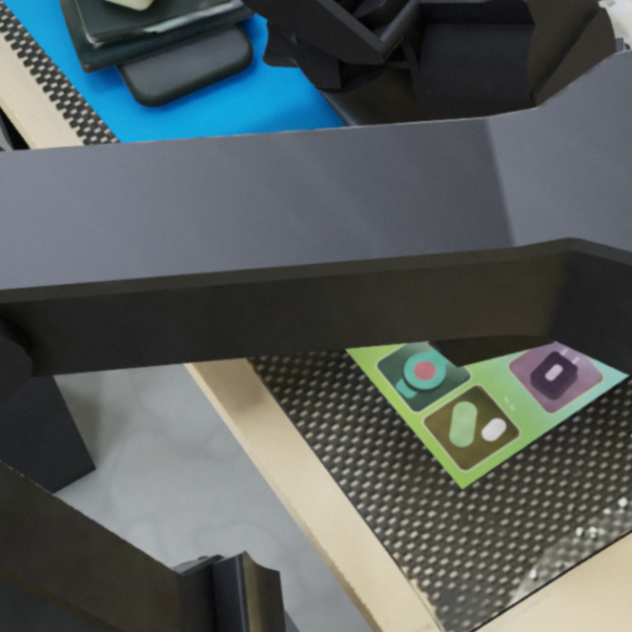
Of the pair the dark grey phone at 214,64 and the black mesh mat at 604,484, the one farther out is the dark grey phone.
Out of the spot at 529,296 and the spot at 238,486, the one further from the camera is the spot at 238,486.
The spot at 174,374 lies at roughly 164.2cm from the camera.
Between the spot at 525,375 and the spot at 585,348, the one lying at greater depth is the spot at 525,375.
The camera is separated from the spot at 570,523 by 71.0cm.
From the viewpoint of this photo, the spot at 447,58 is 54.6cm away.
